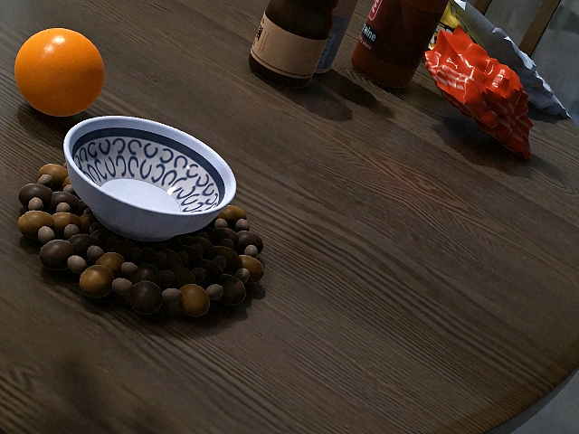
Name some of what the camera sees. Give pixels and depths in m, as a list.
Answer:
- orange (48, 61): 0.551 m
- red packet (498, 99): 0.780 m
- chair (540, 23): 1.610 m
- blue white round dish (110, 155): 0.507 m
- dark sauce jar (278, 59): 0.756 m
- brown bead trivet (207, 242): 0.502 m

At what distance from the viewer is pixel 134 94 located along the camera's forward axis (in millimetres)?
659

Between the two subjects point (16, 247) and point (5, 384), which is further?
point (16, 247)

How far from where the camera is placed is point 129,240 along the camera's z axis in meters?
0.481

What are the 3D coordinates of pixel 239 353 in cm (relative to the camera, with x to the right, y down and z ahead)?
(-2.6, 7.2, 45.7)

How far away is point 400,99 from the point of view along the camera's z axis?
2.805 feet

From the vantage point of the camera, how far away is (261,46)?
0.762 m

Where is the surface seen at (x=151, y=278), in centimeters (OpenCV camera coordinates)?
(-7.2, 3.3, 45.9)

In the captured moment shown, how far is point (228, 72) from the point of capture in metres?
0.757

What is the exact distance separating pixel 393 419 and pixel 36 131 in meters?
0.292

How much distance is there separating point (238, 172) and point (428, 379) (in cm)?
20.8

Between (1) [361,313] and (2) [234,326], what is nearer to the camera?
(2) [234,326]

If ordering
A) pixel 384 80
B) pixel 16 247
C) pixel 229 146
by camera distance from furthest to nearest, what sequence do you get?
pixel 384 80 > pixel 229 146 > pixel 16 247

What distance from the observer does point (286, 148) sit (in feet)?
2.215

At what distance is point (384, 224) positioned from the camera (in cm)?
63.0

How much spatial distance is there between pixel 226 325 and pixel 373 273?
0.437 ft

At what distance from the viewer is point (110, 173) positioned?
0.504 m

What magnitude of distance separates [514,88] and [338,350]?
39.0 centimetres
